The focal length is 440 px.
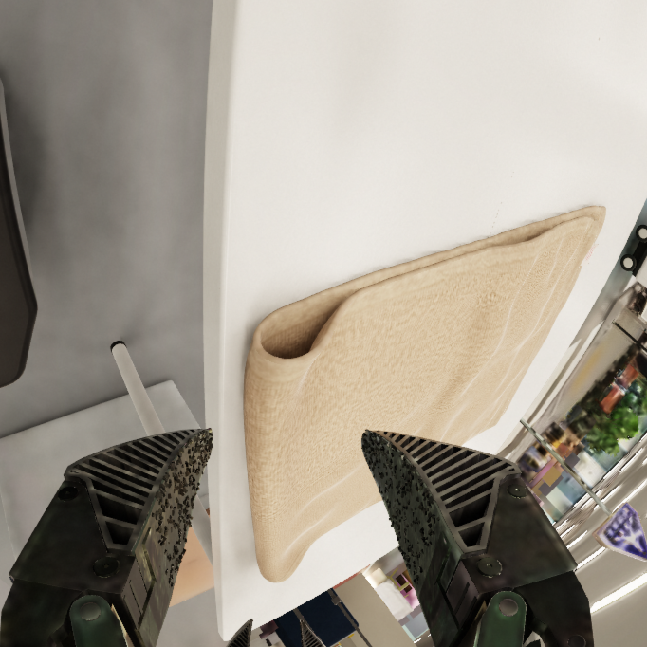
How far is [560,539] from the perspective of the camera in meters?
0.074

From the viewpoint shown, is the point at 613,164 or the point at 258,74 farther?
the point at 613,164

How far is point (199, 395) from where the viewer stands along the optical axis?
4.588ft

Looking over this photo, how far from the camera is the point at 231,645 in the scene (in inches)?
13.59

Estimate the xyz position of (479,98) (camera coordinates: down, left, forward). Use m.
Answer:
(-0.109, -0.078, 0.186)

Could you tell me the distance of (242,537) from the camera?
33.3 cm

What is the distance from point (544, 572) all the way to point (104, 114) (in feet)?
3.074

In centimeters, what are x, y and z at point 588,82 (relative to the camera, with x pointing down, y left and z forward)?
(-16.7, -18.5, 23.3)

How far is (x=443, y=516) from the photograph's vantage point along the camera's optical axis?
0.270ft

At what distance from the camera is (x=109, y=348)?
1.066 metres

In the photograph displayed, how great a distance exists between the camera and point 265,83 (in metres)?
0.126

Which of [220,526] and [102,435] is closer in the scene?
[220,526]

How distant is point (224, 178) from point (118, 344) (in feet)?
3.453

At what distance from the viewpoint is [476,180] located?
8.79 inches

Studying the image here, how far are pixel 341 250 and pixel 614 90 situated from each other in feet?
0.916

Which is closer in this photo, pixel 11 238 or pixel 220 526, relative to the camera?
pixel 220 526

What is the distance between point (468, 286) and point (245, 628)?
14.86 inches
